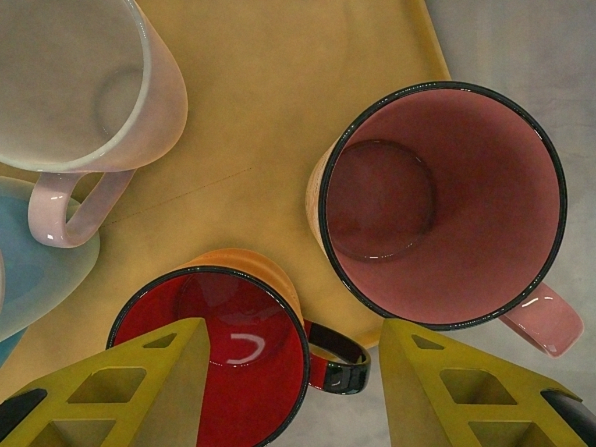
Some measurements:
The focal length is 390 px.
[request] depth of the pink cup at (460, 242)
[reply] Somewhere near 20.0 cm.
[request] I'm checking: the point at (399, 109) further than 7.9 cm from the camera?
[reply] Yes.
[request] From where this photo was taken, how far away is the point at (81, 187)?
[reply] It's about 24.6 cm away.
